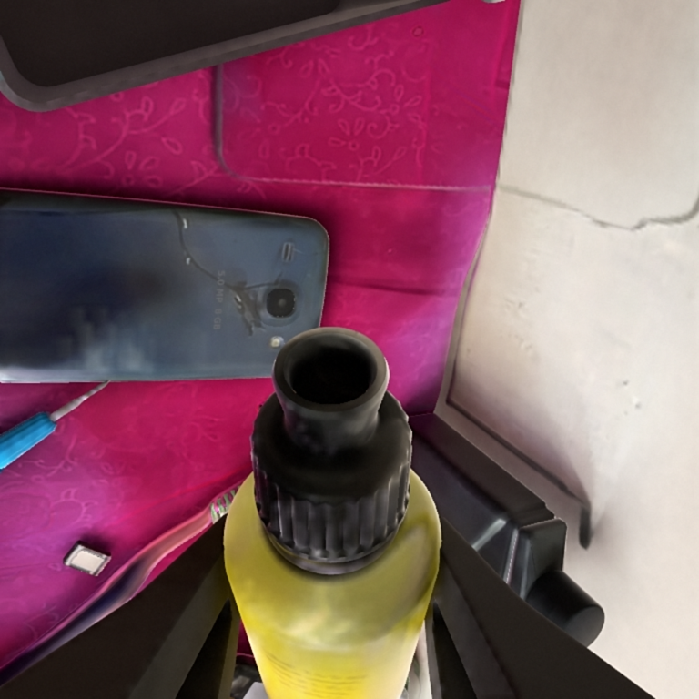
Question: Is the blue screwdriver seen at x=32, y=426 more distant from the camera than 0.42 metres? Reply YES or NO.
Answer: NO.

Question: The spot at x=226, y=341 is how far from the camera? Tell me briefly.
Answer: Around 0.240 metres.

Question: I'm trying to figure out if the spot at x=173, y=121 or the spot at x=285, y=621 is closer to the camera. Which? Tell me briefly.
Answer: The spot at x=285, y=621 is closest.

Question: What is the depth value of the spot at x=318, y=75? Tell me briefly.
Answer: I'd say 0.228 metres.

